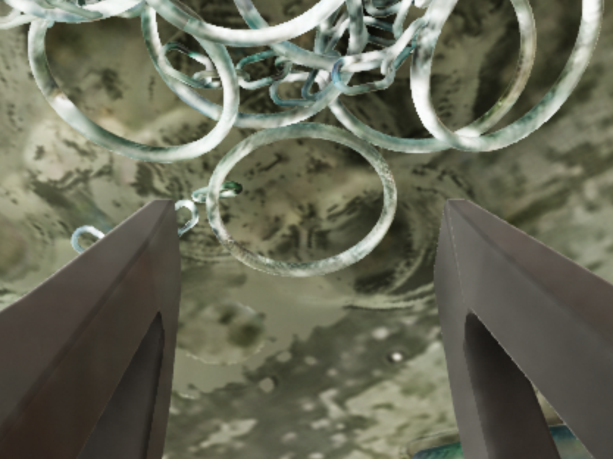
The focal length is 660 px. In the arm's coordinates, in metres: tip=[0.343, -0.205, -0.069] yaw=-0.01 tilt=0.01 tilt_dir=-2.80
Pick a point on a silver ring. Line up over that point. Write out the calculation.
Silver ring: at (331, 264)
Where the gripper would land: (306, 197)
Offset right in the image ≈ 0.004 m
Offset up in the image ≈ -0.011 m
Image right, in the arm's axes = (cos(yaw), sin(yaw)) = (cos(-0.01), sin(-0.01)) = (1.000, -0.010)
Image up, in the arm's axes = (-sin(yaw), cos(yaw)) = (0.010, 1.000)
Move = offset right × image right + offset up × image up = 0.004 × (1.000, -0.010) + (-0.011) × (0.010, 1.000) = (0.004, -0.011) m
Target = tip + move = (0.343, -0.205) + (0.004, -0.011) = (0.347, -0.216) m
Distance to move = √(0.004² + (-0.011)²) = 0.012 m
Lined up before moving (within 0.02 m)? 0.012 < 0.02, so yes
